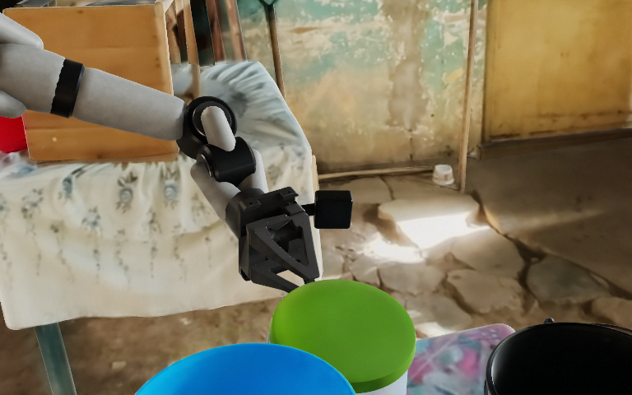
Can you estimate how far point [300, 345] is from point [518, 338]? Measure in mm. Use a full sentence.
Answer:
In the real scene, point [518, 338] and point [300, 345] are separated by 192 mm, point to point.
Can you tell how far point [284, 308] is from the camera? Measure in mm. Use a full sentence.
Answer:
Point [284, 308] appears at a camera distance of 661 mm.
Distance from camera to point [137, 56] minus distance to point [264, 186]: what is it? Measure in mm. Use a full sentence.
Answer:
Seen from the camera, point [137, 56] lies further off than point [264, 186] by about 840 mm.
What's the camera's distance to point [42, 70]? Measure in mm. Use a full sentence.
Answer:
The distance from the camera to point [42, 70] is 744 mm.
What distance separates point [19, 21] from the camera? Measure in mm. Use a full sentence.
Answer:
By my estimate, point [19, 21] is 1580 mm from the camera.
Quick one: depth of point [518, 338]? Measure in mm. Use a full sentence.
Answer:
The z-distance from the camera to point [518, 338] is 615 mm.
